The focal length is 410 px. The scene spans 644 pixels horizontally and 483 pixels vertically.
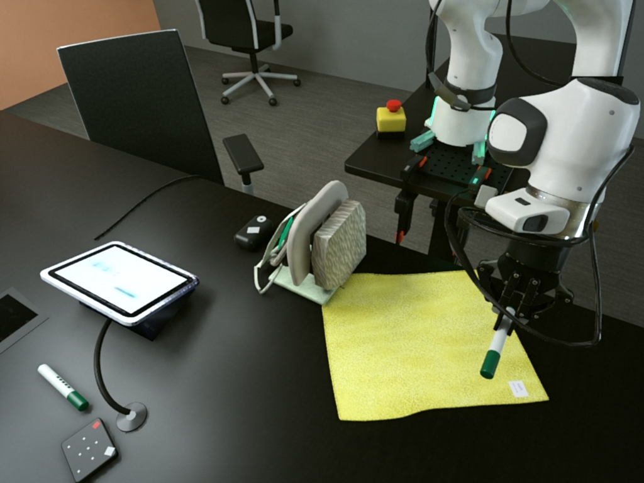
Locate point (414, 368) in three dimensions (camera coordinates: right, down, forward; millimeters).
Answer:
(171, 236, 770)

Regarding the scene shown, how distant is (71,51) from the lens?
141.3 centimetres

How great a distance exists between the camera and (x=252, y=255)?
39.44 inches

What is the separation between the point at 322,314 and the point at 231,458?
0.318m

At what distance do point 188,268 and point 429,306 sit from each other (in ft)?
1.826

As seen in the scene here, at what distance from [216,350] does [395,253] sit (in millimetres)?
459

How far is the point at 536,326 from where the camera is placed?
0.827m

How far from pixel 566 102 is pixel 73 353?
3.065ft

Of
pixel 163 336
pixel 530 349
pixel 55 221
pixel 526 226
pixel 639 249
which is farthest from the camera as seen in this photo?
pixel 639 249

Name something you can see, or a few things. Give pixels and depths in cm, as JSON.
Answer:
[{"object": "tablet", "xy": [118, 292], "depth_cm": 82.1}, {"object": "green white marker", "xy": [57, 380], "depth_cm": 76.2}, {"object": "emergency stop button", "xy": [386, 123], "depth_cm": 109.7}]

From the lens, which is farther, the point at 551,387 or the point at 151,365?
the point at 151,365

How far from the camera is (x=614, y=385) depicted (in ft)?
2.407

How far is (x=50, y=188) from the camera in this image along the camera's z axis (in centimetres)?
123.7

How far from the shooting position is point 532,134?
0.517 m

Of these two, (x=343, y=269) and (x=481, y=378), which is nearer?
(x=481, y=378)

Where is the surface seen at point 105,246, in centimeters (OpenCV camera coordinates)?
(-50.8, 1.1, 97.0)

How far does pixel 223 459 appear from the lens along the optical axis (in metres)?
0.668

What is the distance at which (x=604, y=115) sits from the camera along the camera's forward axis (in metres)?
0.455
